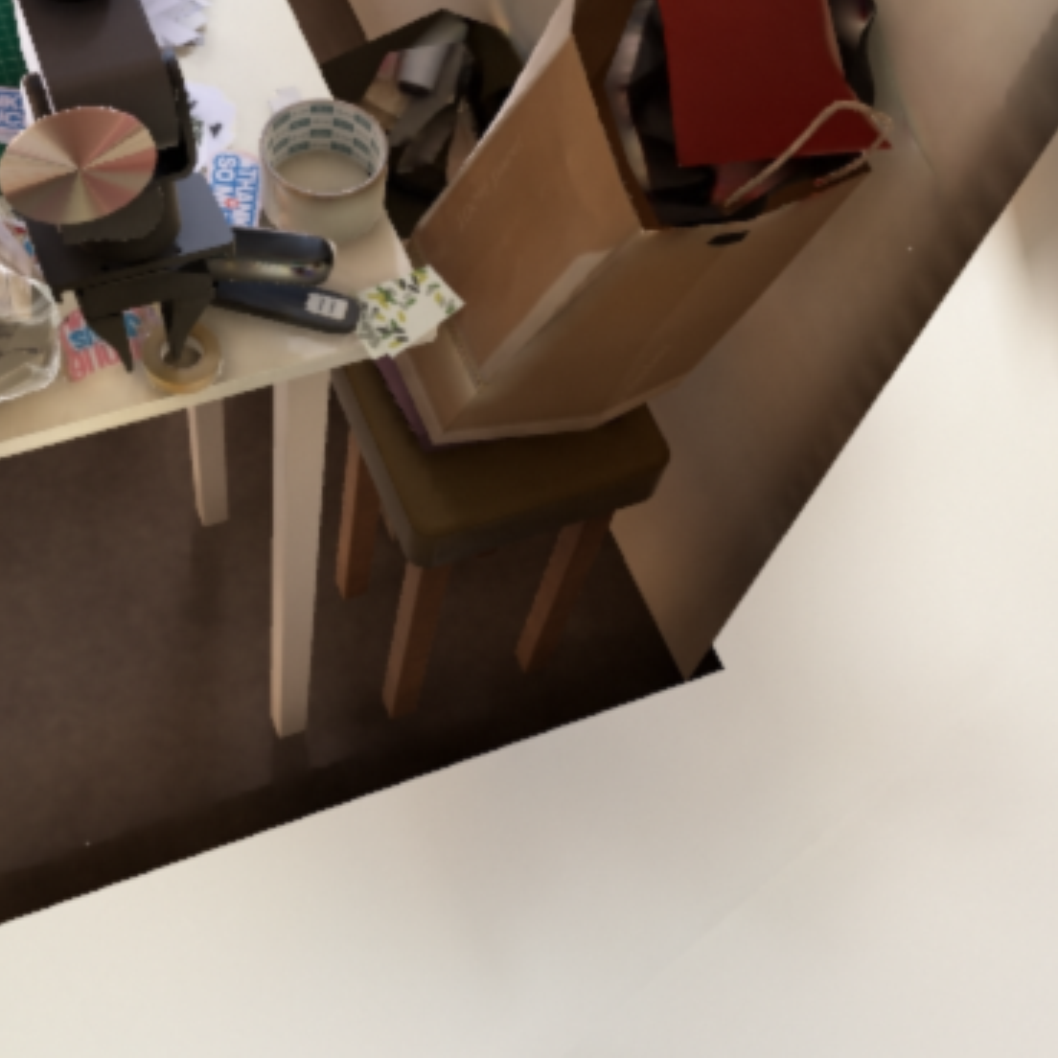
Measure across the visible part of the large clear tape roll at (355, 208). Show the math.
Actual span: about 8.0 cm
Opposite edges: (258, 171), (388, 171)
Span in the image = 388 - 258 = 130 px
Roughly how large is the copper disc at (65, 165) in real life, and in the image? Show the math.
Actual span: about 7.1 cm
Opposite edges: (0, 165), (154, 165)
Span in the image = 154 - 0 = 154 px
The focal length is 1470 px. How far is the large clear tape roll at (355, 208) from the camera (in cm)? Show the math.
Distance = focal length * actual span / span in the image = 1470 * 8.0 / 130 = 90.5 cm
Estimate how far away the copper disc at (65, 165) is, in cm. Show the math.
Distance = focal length * actual span / span in the image = 1470 * 7.1 / 154 = 67.8 cm
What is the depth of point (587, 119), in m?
0.951
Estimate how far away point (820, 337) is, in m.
1.189
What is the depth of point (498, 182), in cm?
104.5
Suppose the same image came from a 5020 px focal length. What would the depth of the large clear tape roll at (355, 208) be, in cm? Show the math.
Distance = focal length * actual span / span in the image = 5020 * 8.0 / 130 = 308.9 cm
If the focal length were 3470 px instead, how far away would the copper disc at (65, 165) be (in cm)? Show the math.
Distance = focal length * actual span / span in the image = 3470 * 7.1 / 154 = 160.0 cm
